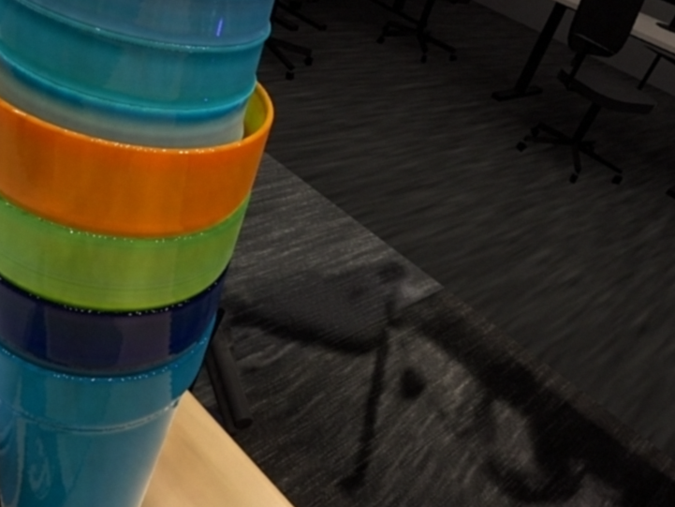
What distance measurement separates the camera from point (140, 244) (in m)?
0.171

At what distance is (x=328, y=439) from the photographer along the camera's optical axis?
171.9 centimetres

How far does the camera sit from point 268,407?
1.746 meters

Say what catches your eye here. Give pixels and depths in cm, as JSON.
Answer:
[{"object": "light blue cup", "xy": [162, 66], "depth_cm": 15.0}, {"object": "green plastic tumbler", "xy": [36, 258], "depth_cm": 17.0}, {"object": "blue plastic tumbler", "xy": [113, 426], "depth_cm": 21.6}, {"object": "orange plastic tumbler", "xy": [154, 181], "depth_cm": 16.1}]

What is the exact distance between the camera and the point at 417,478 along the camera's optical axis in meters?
1.709

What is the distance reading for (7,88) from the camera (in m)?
0.157

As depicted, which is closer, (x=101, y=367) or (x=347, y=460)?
(x=101, y=367)

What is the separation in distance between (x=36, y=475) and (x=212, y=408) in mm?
1500

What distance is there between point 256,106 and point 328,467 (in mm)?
1557

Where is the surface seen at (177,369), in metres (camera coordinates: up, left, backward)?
(-0.040, 0.055, -0.216)

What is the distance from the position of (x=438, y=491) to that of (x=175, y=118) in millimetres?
1701

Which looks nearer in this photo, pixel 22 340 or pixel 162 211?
pixel 162 211

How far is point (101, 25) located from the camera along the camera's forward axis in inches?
5.53

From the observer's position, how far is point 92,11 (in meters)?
0.139

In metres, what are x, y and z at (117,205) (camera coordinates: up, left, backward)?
(0.012, 0.056, -0.162)

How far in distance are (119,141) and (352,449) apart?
5.449 ft

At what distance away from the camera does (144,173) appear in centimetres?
15.8

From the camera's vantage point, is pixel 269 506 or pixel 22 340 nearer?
pixel 22 340
